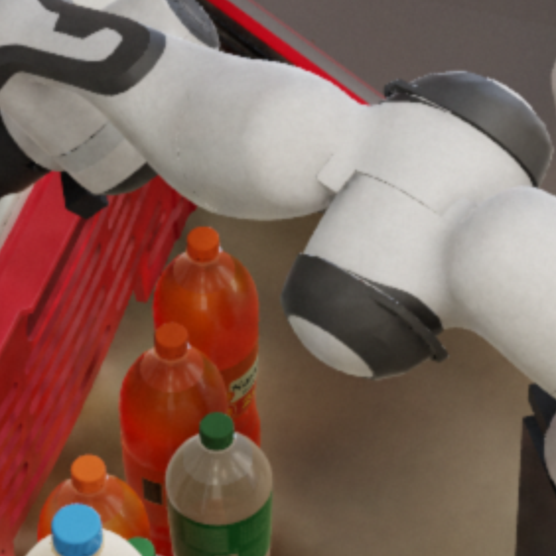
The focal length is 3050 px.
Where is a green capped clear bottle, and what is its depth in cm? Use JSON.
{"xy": [225, 547], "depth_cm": 263.5}
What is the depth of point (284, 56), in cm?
274.4
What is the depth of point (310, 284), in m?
1.974
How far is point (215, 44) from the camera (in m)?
2.384
